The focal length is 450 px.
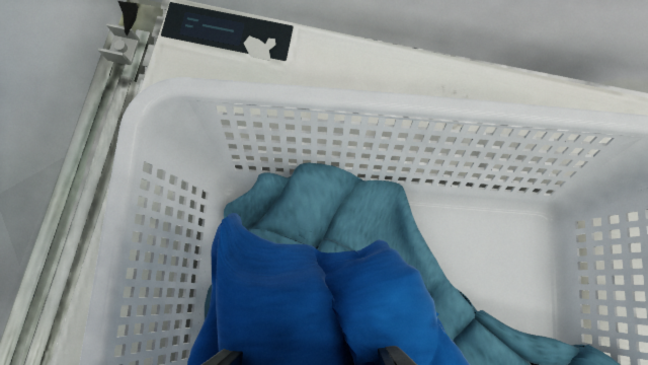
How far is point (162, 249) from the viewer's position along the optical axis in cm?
28.9

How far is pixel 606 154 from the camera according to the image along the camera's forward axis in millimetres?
300

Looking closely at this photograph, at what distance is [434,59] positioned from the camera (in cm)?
40.0

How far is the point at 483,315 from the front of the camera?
0.310m

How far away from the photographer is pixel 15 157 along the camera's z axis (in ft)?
1.187

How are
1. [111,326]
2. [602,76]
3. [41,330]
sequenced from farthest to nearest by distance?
[602,76]
[41,330]
[111,326]

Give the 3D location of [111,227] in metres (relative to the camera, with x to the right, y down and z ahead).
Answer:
(-0.119, 0.025, 0.253)

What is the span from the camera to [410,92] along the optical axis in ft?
1.286

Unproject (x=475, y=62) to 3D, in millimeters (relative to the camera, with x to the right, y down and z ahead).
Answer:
(134, -106, 400)

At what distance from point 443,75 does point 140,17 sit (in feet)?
1.072

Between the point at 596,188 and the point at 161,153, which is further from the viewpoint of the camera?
the point at 596,188

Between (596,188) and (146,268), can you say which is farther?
(596,188)

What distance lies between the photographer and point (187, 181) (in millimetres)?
317

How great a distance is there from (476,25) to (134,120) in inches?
12.24

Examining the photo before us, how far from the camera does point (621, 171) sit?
1.014ft

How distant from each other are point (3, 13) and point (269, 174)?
0.723 feet

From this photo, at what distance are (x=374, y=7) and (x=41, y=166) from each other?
1.080 feet

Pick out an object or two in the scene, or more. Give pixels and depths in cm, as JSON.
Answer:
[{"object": "white plastic basket", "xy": [487, 228], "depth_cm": 36.4}]
